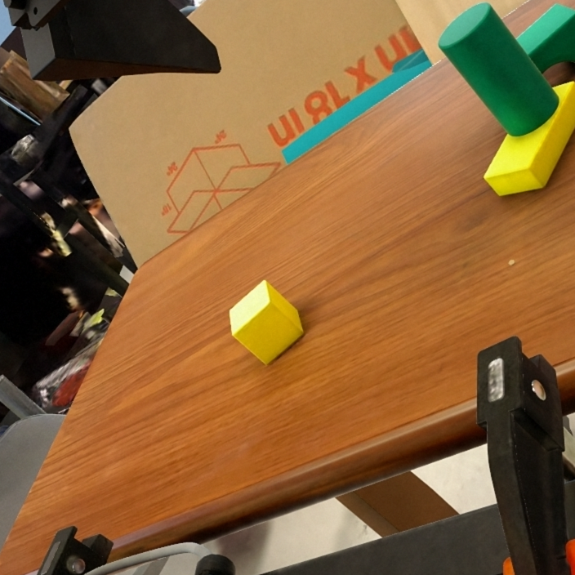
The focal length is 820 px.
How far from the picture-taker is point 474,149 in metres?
0.468

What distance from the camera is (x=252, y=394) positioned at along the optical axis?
46.2 centimetres

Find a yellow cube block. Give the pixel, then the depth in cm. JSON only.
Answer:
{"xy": [261, 327], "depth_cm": 45.9}

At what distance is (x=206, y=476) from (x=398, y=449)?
130mm

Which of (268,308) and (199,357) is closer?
(268,308)

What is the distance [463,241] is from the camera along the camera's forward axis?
16.28 inches

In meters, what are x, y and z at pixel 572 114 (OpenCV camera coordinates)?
(0.141, -0.085, 0.407)

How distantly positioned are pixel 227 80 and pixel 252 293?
1.104 ft

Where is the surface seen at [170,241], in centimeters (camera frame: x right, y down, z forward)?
(-11.9, -4.7, 83.2)

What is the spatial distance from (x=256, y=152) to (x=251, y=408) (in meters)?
0.357

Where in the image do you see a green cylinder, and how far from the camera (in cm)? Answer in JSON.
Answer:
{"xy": [512, 93], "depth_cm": 39.3}

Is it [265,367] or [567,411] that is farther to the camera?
[265,367]

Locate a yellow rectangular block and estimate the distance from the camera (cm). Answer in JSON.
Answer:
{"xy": [523, 168], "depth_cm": 38.9}

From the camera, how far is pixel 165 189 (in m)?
0.819

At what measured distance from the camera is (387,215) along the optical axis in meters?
0.491

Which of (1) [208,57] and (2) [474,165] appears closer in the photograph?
(1) [208,57]

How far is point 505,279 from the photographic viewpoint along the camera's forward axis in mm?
368

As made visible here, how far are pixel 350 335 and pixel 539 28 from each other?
0.194m

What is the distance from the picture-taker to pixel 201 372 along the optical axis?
53.1 cm

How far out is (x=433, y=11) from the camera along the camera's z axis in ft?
2.091
